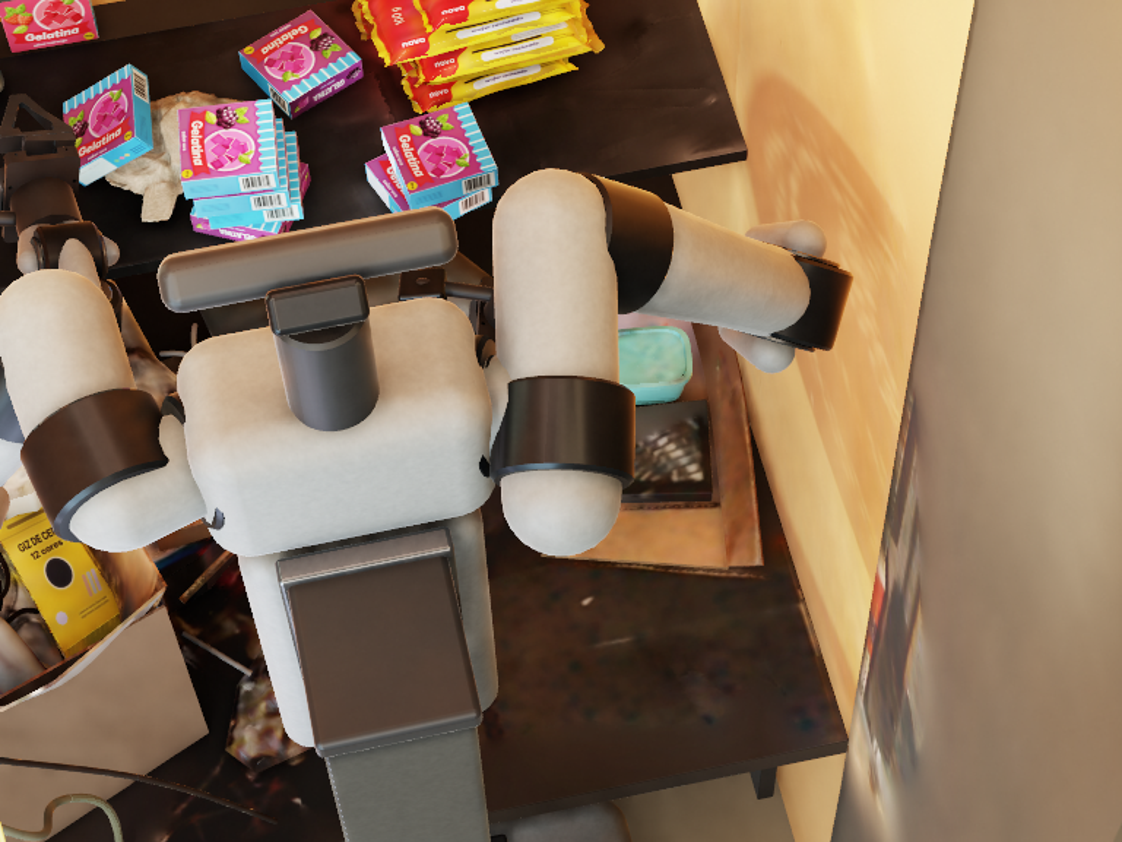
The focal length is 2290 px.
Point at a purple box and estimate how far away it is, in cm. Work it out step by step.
Pixel: (218, 168)
Edges: (179, 153), (277, 144)
Apparent span = √((277 − 179)² + (153 − 144)²) = 98 px
True span ≈ 9.0 cm
Distance from the camera = focal length × true span / apparent span = 2290 × 9.0 / 98 = 210.3 cm
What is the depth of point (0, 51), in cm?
232.5
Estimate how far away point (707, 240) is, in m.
1.60
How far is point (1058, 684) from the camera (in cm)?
156.3
